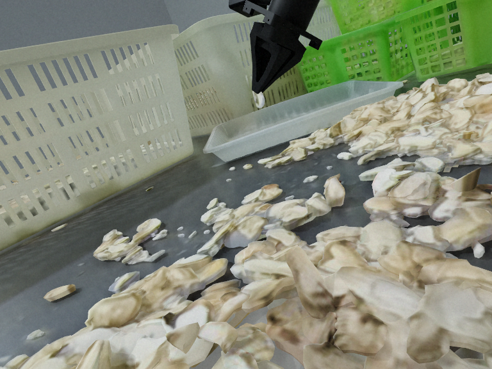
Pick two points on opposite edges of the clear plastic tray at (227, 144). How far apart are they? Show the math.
Physical size ~ 26.9 cm
Edges: (203, 149), (401, 82)
Size in pixels = sqrt((401 - 203)**2 + (149 - 82)**2) = 209 px
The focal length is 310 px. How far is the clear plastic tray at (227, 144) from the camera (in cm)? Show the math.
Distance = focal length * physical size / size in pixels = 310 * 26.9 / 209 = 39.9 cm
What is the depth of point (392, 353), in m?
0.090
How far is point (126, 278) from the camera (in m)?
0.191
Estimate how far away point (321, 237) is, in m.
0.160
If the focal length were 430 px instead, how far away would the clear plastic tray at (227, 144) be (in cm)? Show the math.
Distance = focal length * physical size / size in pixels = 430 * 26.9 / 209 = 55.3 cm
